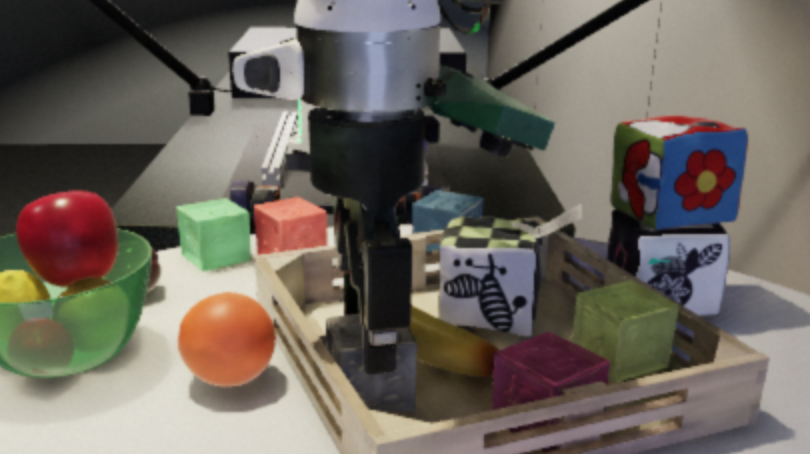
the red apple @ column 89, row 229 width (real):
73 mm.
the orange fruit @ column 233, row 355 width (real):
69 mm.
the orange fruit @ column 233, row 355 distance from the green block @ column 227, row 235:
262 mm.
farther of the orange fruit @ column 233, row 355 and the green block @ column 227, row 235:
The green block.
